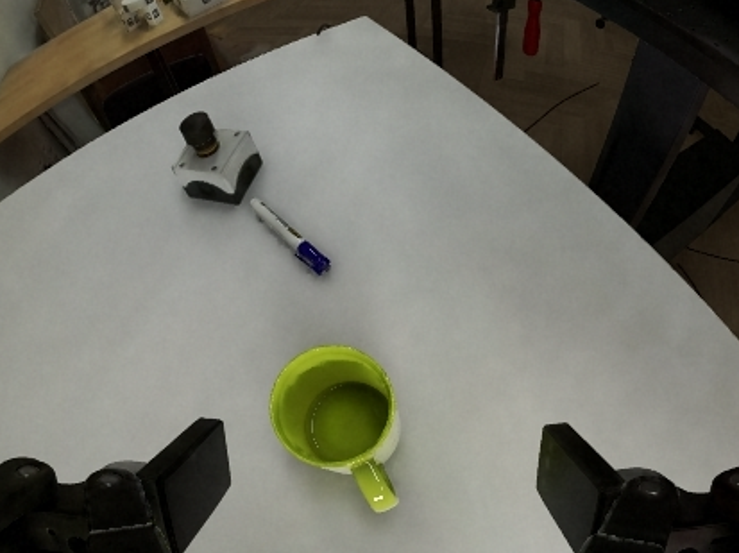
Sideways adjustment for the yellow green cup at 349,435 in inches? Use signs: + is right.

-1.4

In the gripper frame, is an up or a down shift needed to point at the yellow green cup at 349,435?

down

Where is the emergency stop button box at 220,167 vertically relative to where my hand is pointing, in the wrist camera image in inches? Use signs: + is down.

-5.6

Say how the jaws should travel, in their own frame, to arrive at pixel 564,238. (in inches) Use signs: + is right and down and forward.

[+7.3, -2.4, +12.7]

